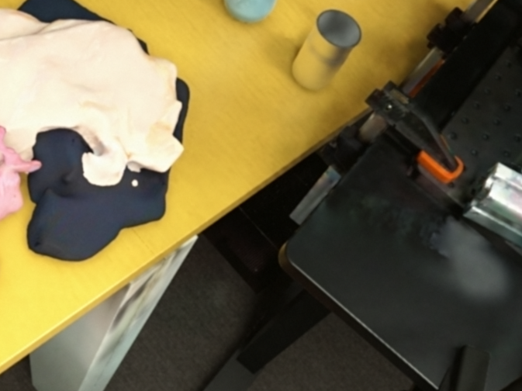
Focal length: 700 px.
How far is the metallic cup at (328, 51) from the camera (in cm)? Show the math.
Physical size ≈ 5.4 cm
Edges: (307, 37), (344, 62)
Size in pixels = √((344 − 307)² + (62 − 37)²) = 45 px
Depth = focal length × physical size / size in pixels = 700 × 5.4 / 45 = 84.0 cm
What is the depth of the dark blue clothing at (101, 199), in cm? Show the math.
Physical size ≈ 14.8 cm
Edges: (28, 188), (165, 210)
Size in pixels = √((165 − 28)² + (210 − 188)²) = 139 px
Depth = focal length × physical size / size in pixels = 700 × 14.8 / 139 = 74.5 cm
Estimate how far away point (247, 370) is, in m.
1.452
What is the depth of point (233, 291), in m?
1.605
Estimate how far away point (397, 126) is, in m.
0.648
